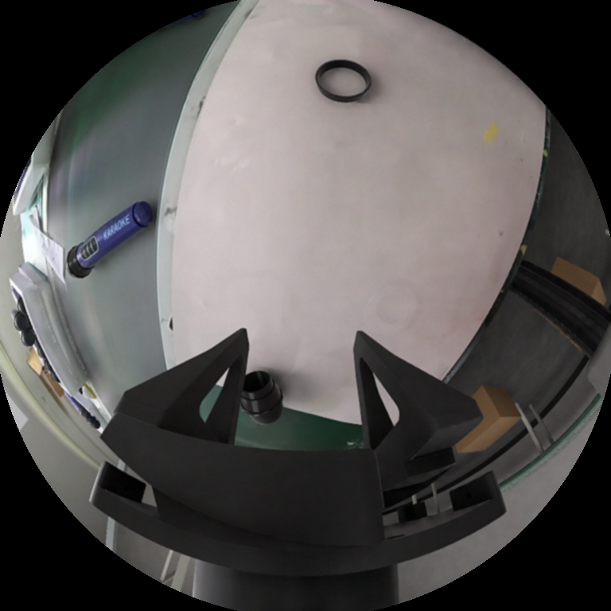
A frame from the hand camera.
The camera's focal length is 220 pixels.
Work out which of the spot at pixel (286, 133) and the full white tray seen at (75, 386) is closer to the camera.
the spot at pixel (286, 133)
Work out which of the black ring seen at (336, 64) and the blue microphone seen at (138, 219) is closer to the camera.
the black ring
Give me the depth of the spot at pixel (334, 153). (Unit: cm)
13.8 cm
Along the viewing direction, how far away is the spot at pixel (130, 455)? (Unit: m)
0.031 m
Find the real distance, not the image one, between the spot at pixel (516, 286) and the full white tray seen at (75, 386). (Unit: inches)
51.6 in
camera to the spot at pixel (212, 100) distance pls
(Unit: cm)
11.8 cm
